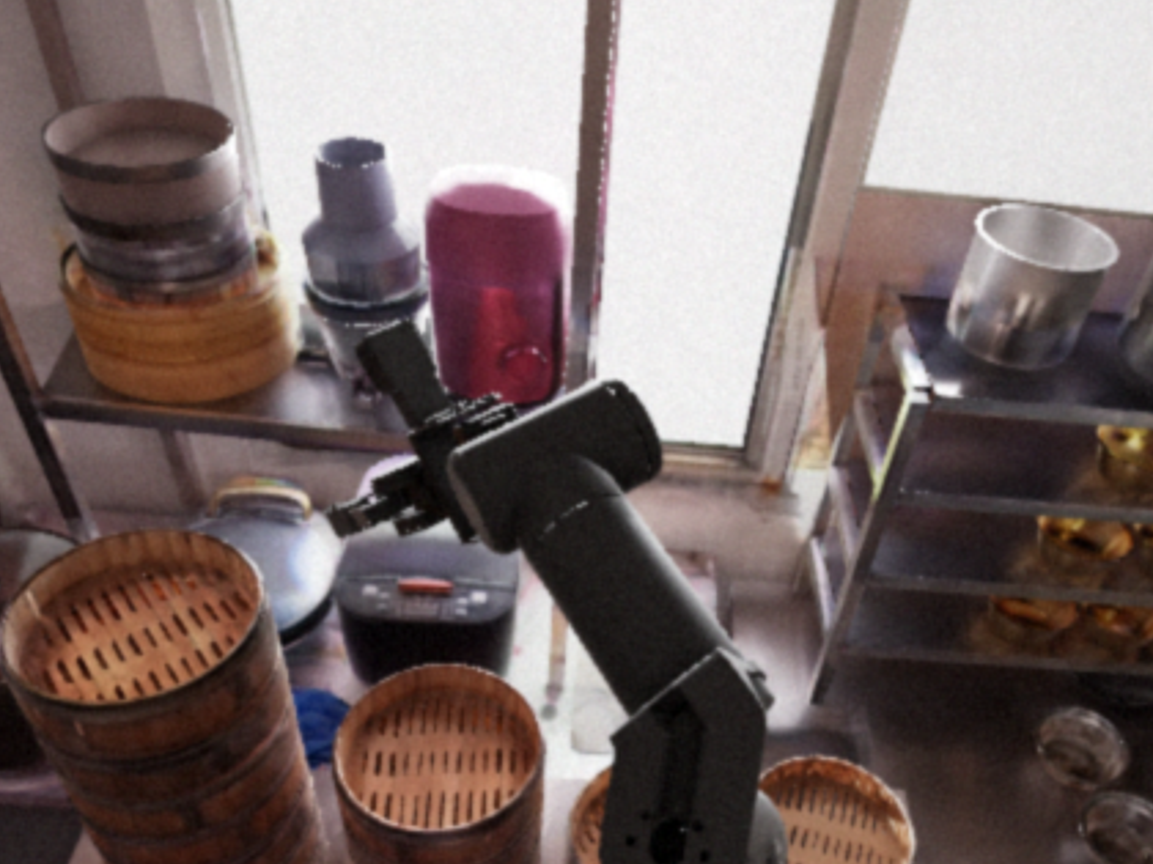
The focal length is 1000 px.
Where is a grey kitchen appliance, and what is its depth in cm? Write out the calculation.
Position in the image: (344, 272)
Edge pixels: (358, 410), (370, 140)
Size in pixels = √((370 − 358)² + (410 − 140)²) = 270 px
Physical size ≈ 31.5 cm
Depth = focal length × physical size / size in pixels = 1000 × 31.5 / 270 = 116.7 cm
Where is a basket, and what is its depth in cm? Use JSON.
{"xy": [212, 709], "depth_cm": 82.0}
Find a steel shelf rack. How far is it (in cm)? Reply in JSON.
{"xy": [940, 456], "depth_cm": 142.9}
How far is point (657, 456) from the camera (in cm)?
64.0
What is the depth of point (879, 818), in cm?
124.5
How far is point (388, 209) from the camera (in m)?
1.151
